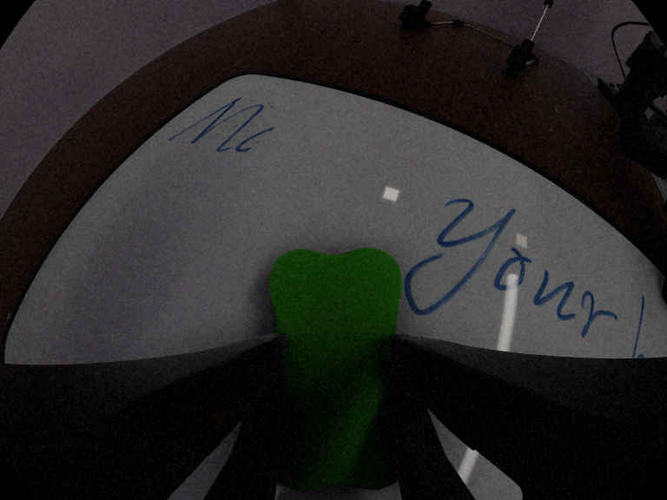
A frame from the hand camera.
What distance separates the whiteboard stand seen at (410, 19) from the camera? Reply in plain English.
Maybe 0.240 meters.

Tell me which of the point at (406, 169) and the whiteboard eraser seen at (328, 438) sits nearer to the lens. Reply in plain English.
The whiteboard eraser seen at (328, 438).

The point at (373, 390) to the whiteboard eraser seen at (328, 438), how far? Reply in plain English.
0.017 meters or so.

Which is the more distant of the point at (367, 211) and the point at (373, 309)? Reply in plain English.
The point at (367, 211), it's more distant.

